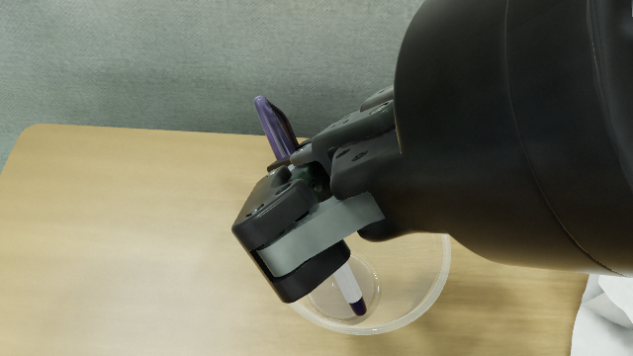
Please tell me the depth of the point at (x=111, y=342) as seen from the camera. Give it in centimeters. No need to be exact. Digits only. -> 27
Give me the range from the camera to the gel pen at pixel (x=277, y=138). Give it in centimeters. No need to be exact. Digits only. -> 21
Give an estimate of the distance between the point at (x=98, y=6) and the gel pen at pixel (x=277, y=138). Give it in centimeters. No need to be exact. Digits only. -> 26
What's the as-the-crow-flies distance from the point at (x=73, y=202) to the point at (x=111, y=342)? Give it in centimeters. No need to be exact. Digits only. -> 11
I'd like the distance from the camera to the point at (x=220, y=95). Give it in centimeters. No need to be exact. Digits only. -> 45
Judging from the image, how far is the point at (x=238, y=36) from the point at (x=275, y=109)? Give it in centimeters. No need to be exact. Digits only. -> 20
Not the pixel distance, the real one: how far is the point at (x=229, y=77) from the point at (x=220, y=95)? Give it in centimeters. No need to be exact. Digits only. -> 3
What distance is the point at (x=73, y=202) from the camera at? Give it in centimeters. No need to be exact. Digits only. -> 32
